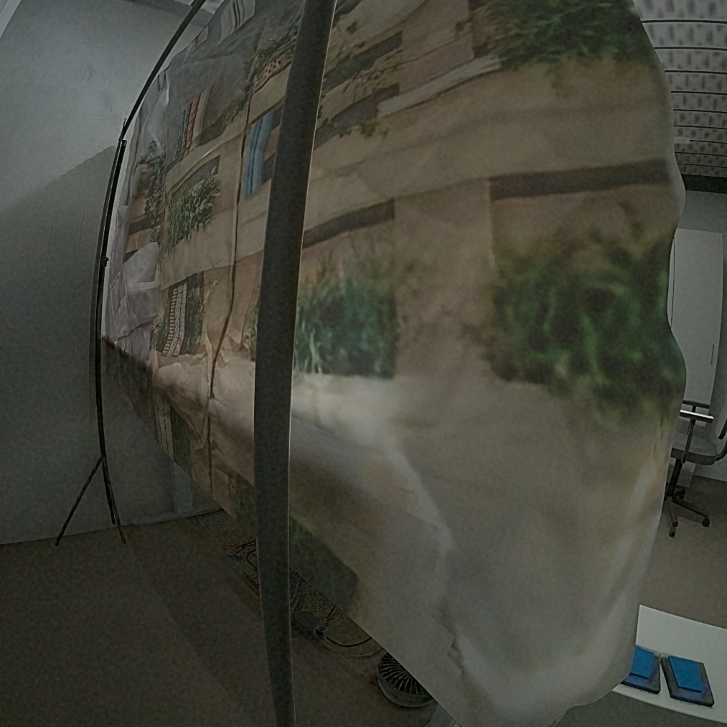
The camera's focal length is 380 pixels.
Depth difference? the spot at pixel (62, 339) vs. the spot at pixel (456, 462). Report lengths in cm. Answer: Around 92 centimetres
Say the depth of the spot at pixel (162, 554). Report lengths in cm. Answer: Around 125 centimetres
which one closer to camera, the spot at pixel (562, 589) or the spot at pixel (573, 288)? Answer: The spot at pixel (562, 589)
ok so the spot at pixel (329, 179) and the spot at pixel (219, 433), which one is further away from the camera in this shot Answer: The spot at pixel (219, 433)
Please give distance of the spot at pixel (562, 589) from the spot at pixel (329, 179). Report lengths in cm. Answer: Around 34 centimetres
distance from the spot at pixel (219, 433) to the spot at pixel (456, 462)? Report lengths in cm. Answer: Around 33 centimetres
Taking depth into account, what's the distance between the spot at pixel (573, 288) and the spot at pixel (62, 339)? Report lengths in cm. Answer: Around 160 centimetres
